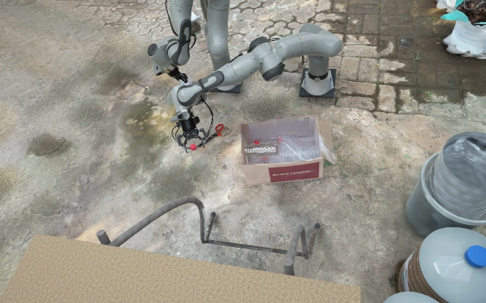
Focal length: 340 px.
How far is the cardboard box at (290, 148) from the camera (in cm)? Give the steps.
Physical size ≈ 44.3 cm
Edge pixels: (241, 154), (332, 144)
Size in pixels = √((332 - 241)² + (154 - 144)²) = 92 px
Depth = focal length × physical size / size in pixels = 340 × 44.3 / 92 = 163.7 cm
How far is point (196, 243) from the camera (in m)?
1.60
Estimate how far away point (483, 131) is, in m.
1.74
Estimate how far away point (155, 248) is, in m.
1.63
